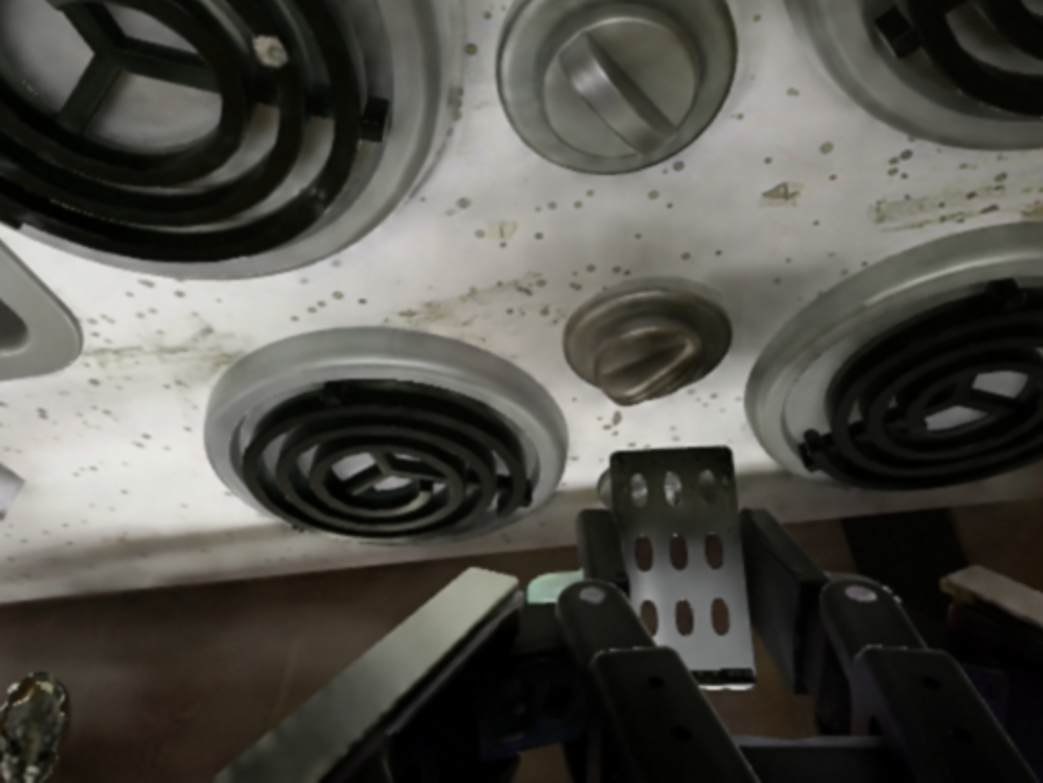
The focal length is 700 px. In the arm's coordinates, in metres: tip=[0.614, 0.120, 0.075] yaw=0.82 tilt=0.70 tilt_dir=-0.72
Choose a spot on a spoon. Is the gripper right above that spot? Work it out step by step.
Spoon: at (32, 748)
Spot straight below the gripper: (636, 313)
Error right in the picture ~ -0.228 m
Error up in the picture ~ -0.163 m
Picture right, in the arm's axes = (cos(yaw), sin(yaw)) = (cos(0.82), sin(0.82)) = (0.682, 0.731)
Picture up, in the arm's axes = (-sin(yaw), cos(yaw)) = (-0.731, 0.682)
Move = error right * picture right + error up * picture up = -0.228 * (0.682, 0.731) + (-0.163) * (-0.731, 0.682) = (-0.036, -0.278) m
New position = tip + move = (0.614, 0.120) + (-0.036, -0.278) = (0.578, -0.158) m
Length of the move = sqrt((-0.036)**2 + (-0.278)**2) = 0.280 m
Lined up (within 0.02 m)? 0.280 >= 0.02, so no
